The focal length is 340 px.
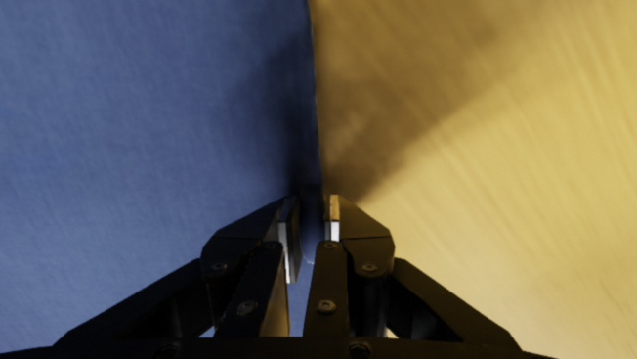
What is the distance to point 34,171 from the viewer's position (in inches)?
5.56

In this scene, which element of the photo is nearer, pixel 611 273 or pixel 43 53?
pixel 43 53

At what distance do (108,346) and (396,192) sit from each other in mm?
120

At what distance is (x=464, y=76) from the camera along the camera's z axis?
4.90 inches

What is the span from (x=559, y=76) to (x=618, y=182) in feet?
0.20

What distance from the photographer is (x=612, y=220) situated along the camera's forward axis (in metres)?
0.15

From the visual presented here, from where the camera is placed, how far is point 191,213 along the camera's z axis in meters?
0.15

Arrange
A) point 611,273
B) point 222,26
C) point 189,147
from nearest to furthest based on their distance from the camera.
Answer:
point 222,26 → point 189,147 → point 611,273

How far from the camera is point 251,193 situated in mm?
142

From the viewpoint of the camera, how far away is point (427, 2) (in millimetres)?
114

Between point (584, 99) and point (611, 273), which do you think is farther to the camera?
point (611, 273)

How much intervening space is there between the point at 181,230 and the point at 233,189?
0.03 metres

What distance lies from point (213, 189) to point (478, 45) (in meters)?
0.12

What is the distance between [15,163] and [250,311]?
0.432 ft

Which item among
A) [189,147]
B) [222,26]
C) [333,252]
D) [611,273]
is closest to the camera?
[333,252]

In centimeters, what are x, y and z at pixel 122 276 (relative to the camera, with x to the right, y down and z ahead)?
(-9.1, 4.5, 16.6)

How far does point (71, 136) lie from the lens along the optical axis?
5.35 inches

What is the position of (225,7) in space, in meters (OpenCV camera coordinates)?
(-0.030, -0.056, 0.112)

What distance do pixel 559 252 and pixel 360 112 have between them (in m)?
0.12

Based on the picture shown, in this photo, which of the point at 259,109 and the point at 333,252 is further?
the point at 259,109

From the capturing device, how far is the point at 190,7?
0.11 m

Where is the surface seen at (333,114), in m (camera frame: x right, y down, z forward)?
(0.006, -0.025, 0.134)

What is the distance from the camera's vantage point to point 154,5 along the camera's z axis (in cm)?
11.4
